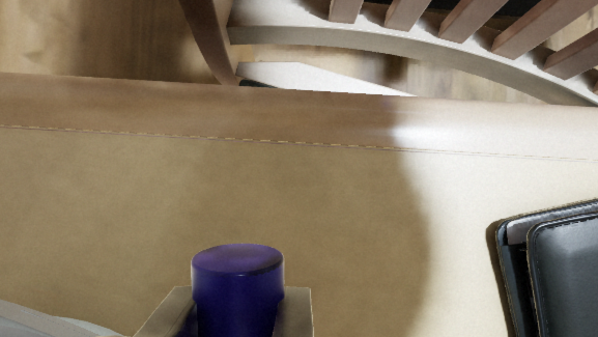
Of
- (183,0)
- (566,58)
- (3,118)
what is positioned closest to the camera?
(3,118)

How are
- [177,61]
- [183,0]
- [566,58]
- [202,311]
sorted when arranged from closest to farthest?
[202,311] → [183,0] → [566,58] → [177,61]

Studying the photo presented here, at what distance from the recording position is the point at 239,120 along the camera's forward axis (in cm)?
24.6

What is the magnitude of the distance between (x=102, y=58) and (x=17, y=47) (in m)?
0.15

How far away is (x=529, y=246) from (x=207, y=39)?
329 millimetres

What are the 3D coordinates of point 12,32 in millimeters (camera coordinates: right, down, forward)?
(-520, -247, 1014)

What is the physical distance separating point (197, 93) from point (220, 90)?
0.40 inches

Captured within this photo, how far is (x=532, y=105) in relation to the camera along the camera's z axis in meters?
0.26

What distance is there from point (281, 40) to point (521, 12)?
0.59 metres

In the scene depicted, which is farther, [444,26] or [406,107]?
[444,26]

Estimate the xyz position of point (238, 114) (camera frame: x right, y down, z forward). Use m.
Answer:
(-0.026, -0.024, 0.246)

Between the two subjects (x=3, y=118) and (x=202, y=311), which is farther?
(x=3, y=118)

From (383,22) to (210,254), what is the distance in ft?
1.24

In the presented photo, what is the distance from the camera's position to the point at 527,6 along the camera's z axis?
0.92 meters

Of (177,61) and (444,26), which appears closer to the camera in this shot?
(444,26)

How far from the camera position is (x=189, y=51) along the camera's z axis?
1017 mm

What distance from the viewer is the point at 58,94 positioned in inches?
9.69

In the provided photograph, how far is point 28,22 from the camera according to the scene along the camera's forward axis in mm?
1014

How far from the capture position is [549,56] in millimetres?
453

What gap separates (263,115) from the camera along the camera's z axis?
0.25 meters

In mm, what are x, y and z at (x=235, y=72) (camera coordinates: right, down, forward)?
(-65, -100, 577)

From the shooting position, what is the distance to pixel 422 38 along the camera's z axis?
0.46 meters

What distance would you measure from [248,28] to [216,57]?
0.07 meters
